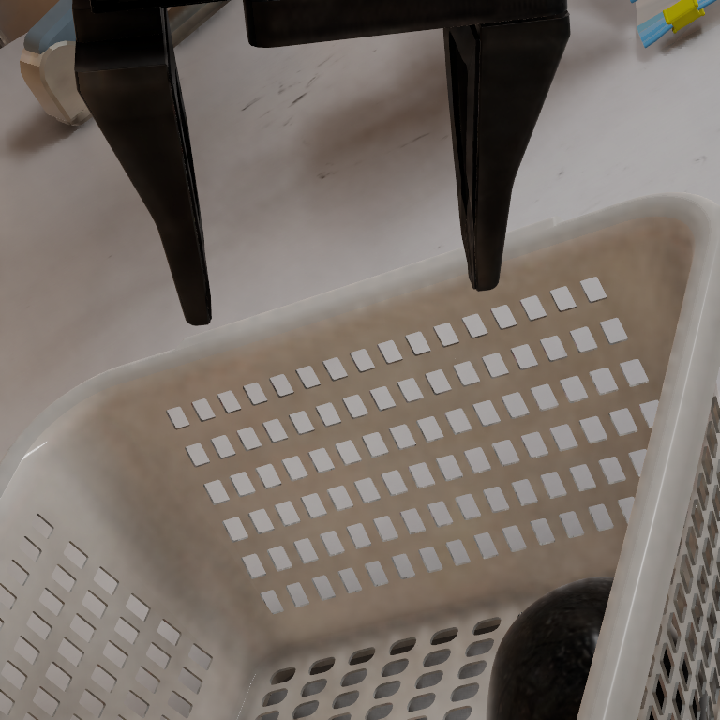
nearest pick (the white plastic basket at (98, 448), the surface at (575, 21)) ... white plastic basket at (98, 448)
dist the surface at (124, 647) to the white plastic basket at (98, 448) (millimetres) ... 65
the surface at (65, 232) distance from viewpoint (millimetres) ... 1198
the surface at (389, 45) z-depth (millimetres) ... 1158
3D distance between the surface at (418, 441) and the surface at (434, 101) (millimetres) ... 368
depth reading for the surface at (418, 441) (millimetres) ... 742
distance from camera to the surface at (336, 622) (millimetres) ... 783
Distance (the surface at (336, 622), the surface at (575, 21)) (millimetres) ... 382
